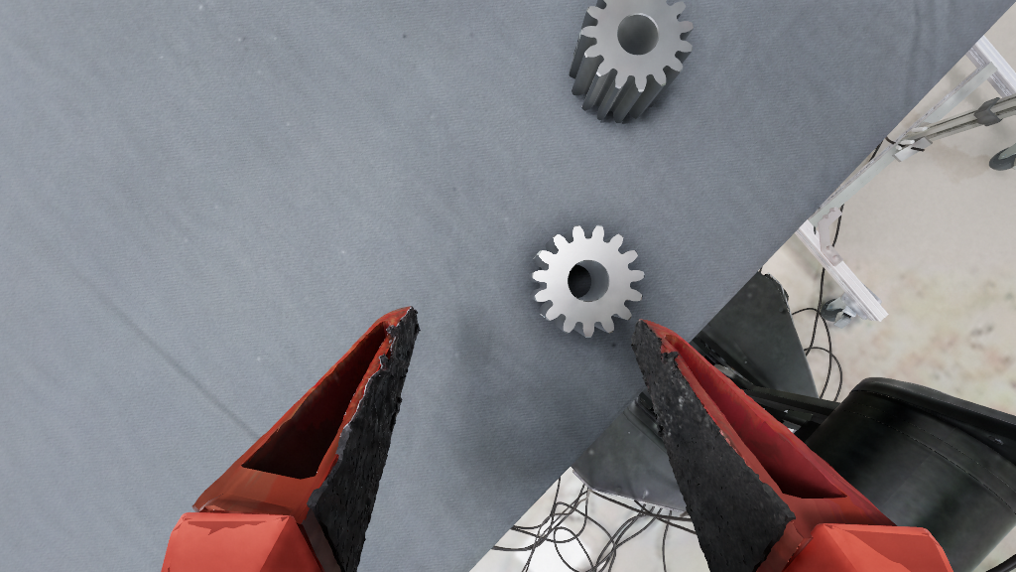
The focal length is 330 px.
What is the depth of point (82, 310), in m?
0.148
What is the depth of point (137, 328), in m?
0.148
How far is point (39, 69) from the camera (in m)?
0.148
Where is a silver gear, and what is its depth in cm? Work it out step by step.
Pixel: (619, 278)
Opposite edges: (547, 241), (626, 319)
Span in the image = sqrt((626 - 547)^2 + (319 - 241)^2) = 111 px
Actual span ≈ 4.3 cm
Distance from the camera = focal length * actual span / span in the image = 330 * 4.3 / 111 = 12.8 cm
